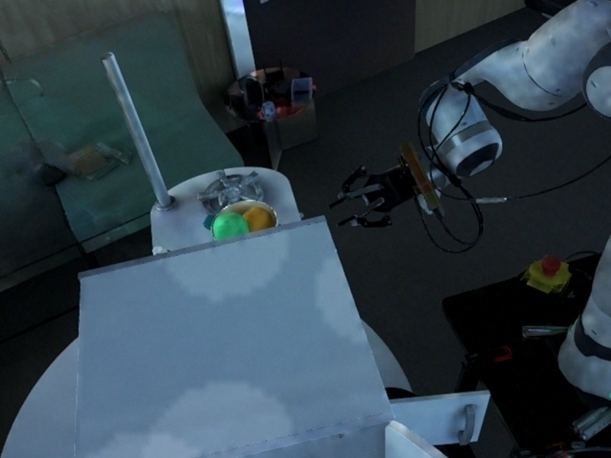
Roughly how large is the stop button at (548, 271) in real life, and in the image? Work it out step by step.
Real size: about 9.9 cm
Opposite edges: (538, 295), (555, 256)
Size in the image = sqrt((555 - 538)^2 + (295 - 256)^2) = 43 px
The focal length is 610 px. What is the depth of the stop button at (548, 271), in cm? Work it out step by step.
Distance = focal length * real size / size in the image = 610 * 9.9 / 43 = 140.4 cm
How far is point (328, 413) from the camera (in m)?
0.530
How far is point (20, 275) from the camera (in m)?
2.479
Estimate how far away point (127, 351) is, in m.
0.604
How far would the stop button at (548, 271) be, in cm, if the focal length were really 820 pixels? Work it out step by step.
Distance = focal length * real size / size in the image = 820 * 9.9 / 43 = 188.8 cm
